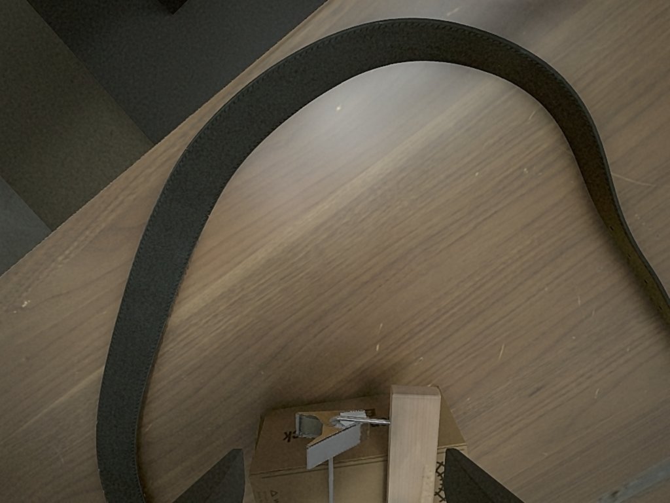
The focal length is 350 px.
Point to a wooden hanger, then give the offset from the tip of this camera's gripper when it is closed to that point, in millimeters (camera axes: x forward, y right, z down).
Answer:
(338, 433), offset (102, -1, 42)

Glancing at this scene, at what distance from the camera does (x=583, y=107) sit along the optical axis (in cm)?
21.2

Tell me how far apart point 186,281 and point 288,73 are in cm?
16.3

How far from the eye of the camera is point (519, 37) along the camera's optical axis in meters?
0.227

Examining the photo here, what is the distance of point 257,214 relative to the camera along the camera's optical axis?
9.96 inches

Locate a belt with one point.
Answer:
(147, 288)

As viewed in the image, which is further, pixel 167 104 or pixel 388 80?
pixel 167 104

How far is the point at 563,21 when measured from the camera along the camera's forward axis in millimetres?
225

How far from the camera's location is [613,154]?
0.797 ft

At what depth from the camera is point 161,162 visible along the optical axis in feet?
0.804

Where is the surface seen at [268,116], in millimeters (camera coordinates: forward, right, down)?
(231, -44, -88)

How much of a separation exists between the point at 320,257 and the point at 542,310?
173mm

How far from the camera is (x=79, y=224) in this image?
10.04 inches

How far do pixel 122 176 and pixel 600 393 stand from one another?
40.2 centimetres

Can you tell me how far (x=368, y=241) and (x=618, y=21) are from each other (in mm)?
212

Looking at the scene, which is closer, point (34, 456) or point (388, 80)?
point (388, 80)

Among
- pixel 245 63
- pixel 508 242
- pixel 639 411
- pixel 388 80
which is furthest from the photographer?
pixel 245 63

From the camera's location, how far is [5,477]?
1.001ft

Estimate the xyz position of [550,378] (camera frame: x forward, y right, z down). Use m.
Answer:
(0.282, 0.172, 0.101)
